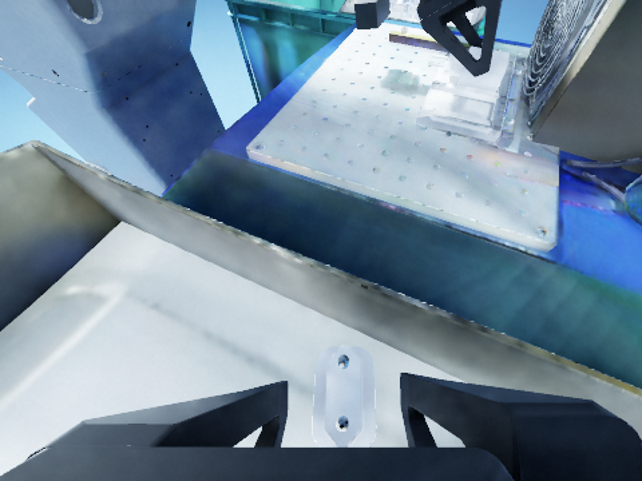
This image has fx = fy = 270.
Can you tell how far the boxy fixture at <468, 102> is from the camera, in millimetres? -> 270 mm.
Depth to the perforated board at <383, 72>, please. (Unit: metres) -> 0.325 m.
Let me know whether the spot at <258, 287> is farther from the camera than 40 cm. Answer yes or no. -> No.
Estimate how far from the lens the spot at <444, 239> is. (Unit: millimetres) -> 206 mm.
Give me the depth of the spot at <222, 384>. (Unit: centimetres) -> 16.5 cm.
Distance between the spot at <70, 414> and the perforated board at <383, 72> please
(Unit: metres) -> 0.406 m.
